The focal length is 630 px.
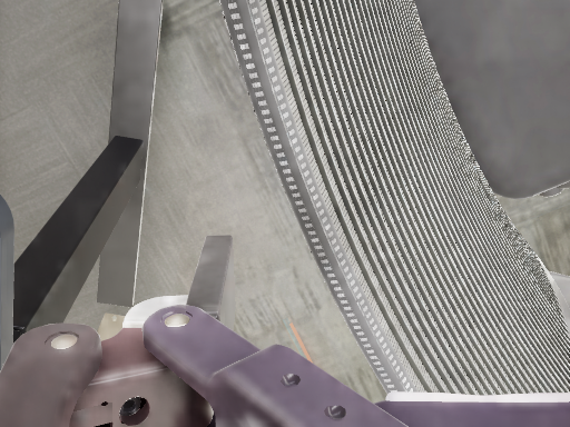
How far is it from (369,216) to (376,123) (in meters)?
0.049

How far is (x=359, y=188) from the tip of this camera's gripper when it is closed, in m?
0.089

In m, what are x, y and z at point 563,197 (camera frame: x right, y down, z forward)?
(0.544, -0.032, 1.235)

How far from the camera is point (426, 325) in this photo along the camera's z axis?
11.48 inches

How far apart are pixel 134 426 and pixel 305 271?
118.2cm

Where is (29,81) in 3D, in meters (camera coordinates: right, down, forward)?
(-0.457, -0.236, 1.131)

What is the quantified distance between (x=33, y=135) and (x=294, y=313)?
61.9 centimetres

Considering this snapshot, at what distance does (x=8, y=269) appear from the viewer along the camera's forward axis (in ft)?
0.858

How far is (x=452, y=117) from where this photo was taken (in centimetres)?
42.6

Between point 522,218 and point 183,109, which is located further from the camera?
point 522,218

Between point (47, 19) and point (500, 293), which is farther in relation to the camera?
point (47, 19)

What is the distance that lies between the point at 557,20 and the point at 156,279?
904 mm

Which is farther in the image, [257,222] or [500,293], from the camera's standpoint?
[257,222]

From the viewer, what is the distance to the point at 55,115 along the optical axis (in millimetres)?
1155

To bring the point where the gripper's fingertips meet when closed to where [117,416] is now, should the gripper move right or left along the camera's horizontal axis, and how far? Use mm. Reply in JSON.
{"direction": "left", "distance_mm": 59}

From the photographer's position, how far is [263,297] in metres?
1.309

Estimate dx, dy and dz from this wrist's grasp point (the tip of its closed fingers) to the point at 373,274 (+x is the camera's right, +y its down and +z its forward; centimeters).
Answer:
(0.5, 1.5, 8.7)

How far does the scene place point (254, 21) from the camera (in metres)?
0.198

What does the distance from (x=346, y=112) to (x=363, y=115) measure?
0.017 meters

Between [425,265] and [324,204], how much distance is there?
0.309 feet

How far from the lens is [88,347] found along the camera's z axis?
10.4 centimetres

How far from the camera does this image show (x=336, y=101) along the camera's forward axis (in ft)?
0.818

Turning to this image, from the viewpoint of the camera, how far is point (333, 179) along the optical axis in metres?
0.241

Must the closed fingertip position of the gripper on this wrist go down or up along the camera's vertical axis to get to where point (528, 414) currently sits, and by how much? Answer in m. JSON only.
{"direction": "down", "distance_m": 0.020}

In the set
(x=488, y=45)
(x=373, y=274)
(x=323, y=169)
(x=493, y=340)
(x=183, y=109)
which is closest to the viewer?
(x=323, y=169)

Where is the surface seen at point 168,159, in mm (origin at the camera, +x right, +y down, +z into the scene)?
(-219, -102, 1192)

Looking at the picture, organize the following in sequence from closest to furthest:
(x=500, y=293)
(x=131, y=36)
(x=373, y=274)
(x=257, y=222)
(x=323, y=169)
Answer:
(x=323, y=169), (x=373, y=274), (x=500, y=293), (x=131, y=36), (x=257, y=222)
